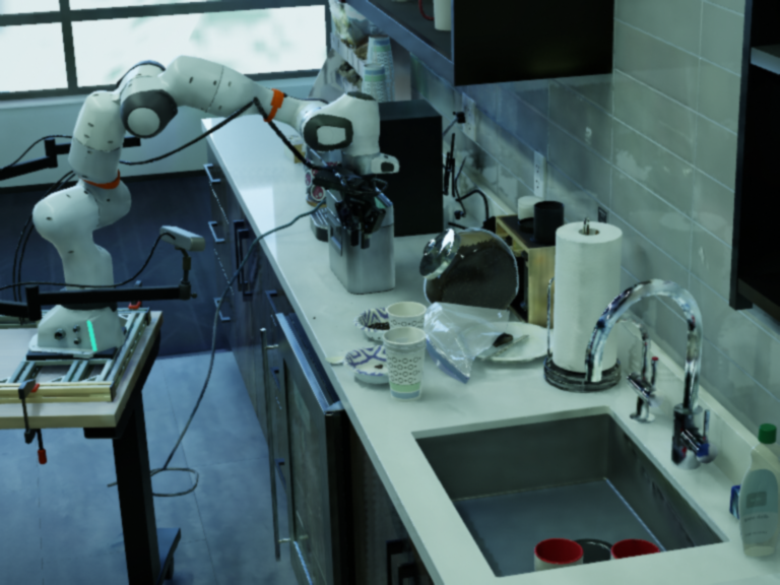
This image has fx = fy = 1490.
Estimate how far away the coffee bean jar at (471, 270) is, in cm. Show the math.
True size ≈ 18.8 cm
Edge pixels: (469, 305), (475, 227)
Apparent size = sqrt((475 - 469)^2 + (305 - 227)^2) = 78 px
Distance = focal length * true size / apparent size = 1490 * 18.8 / 78 = 359.1 cm
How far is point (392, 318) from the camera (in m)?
3.22
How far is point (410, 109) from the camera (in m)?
4.03
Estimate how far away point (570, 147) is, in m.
3.42
